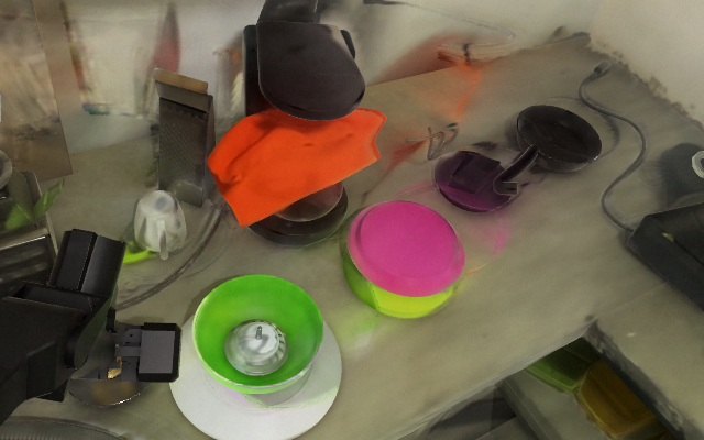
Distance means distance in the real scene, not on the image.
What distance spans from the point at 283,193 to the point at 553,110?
669 millimetres

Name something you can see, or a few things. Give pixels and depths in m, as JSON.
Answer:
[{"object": "white cup", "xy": [162, 238], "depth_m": 0.867}, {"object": "green bowl", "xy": [243, 306], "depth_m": 0.832}, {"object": "orange cloth", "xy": [299, 164], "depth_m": 0.865}, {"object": "dark purple round lid", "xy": [458, 187], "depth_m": 1.071}, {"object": "pink round dish", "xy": [393, 240], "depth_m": 0.915}, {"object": "box grater", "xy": [182, 149], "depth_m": 0.927}]

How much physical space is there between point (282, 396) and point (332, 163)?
0.322m

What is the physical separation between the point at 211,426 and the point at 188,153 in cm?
39.4

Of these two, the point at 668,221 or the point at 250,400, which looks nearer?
the point at 250,400

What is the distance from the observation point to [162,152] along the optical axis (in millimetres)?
938

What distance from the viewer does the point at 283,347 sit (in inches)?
31.55

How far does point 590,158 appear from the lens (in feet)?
3.944

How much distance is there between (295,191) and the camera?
0.868m

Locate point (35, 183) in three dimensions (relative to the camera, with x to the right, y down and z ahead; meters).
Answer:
(-0.410, -0.048, 0.813)

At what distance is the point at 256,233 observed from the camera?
963 millimetres

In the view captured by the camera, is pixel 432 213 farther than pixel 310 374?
Yes

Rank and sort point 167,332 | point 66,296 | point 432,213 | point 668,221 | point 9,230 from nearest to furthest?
point 66,296, point 167,332, point 9,230, point 432,213, point 668,221

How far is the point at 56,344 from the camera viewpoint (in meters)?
0.464

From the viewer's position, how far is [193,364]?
0.792 metres

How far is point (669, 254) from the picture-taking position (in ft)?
3.374

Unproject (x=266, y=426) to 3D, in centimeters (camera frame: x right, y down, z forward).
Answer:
(-10.3, 25.0, 76.2)

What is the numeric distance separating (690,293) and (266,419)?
2.338 feet
